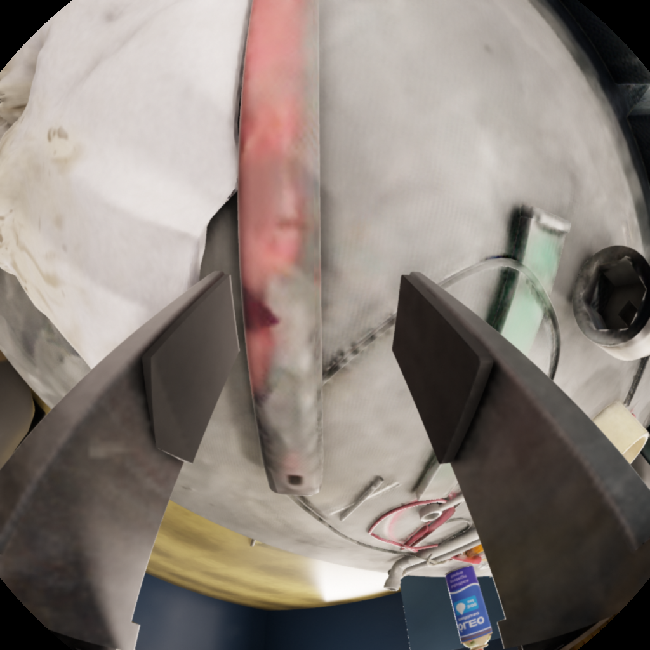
<question>Between the blue spray can at (457, 578) and the spot at (193, 174), which is nearer the lens?</question>
<answer>the spot at (193, 174)</answer>
<question>Between the small silver combination wrench at (428, 510) and the spot at (541, 239), which is nearer the lens?</question>
<answer>the spot at (541, 239)</answer>
<question>Between the green flat bar at (543, 230) and the spot at (56, 248), which is nearer the lens?</question>
<answer>the spot at (56, 248)</answer>
<question>Between the spot at (50, 292) and the spot at (122, 429), which is nearer the lens?</question>
<answer>the spot at (122, 429)</answer>
<question>Between the spot at (33, 409) and the spot at (411, 391), which is nearer the lens?</question>
<answer>the spot at (411, 391)</answer>
<question>I need the actual distance from the blue spray can at (457, 578) to the green flat bar at (543, 230), not the on-screen one.</question>
<answer>55.3 centimetres</answer>
<question>Q: distance between the spot at (193, 174) and the small silver combination wrench at (428, 510)?</question>
<answer>26.5 centimetres</answer>
